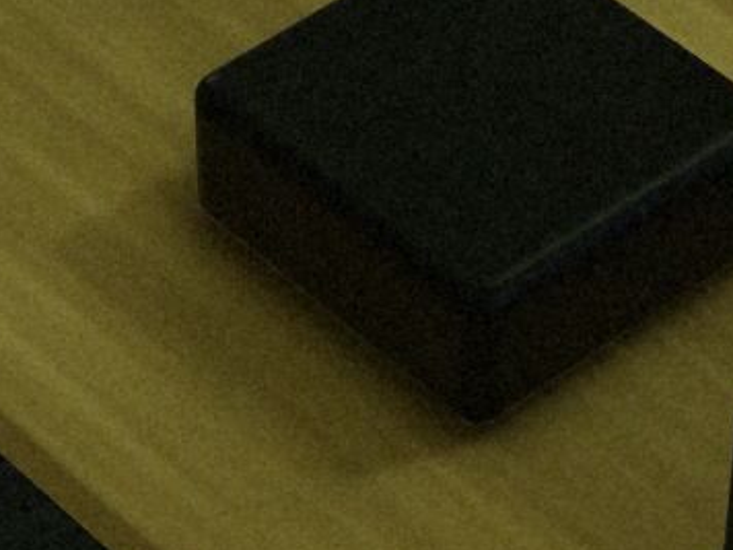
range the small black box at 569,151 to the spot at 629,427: 0.075 m.
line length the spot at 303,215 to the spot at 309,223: 0.003 m.
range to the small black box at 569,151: 1.104 m.
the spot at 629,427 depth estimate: 1.105 m.
